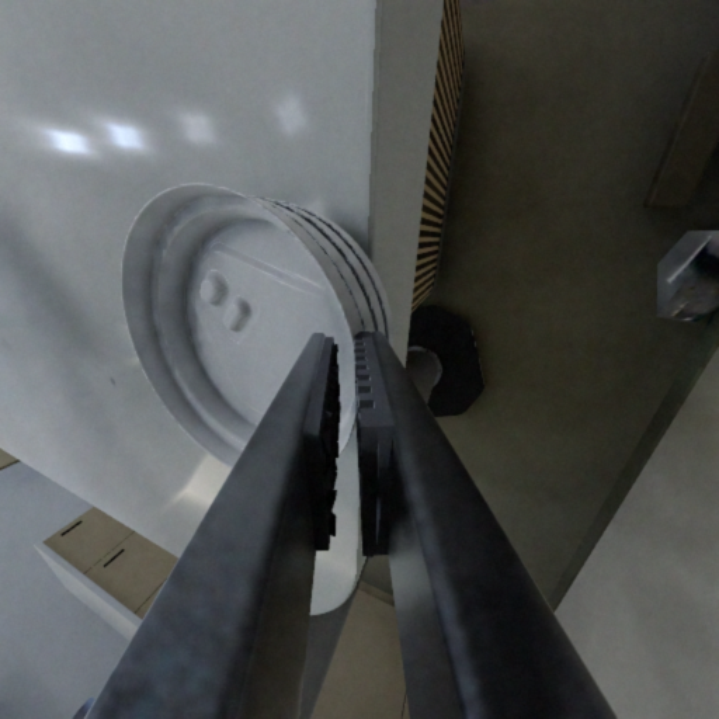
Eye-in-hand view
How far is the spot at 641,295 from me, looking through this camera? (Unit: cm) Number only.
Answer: 85.9
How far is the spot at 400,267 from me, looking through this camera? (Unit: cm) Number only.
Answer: 14.4
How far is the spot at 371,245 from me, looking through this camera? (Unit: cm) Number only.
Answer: 10.2
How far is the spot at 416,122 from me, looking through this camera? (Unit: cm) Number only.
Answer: 12.4
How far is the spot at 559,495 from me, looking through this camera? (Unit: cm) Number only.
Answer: 121.7
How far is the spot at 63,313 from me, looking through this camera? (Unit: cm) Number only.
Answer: 20.9
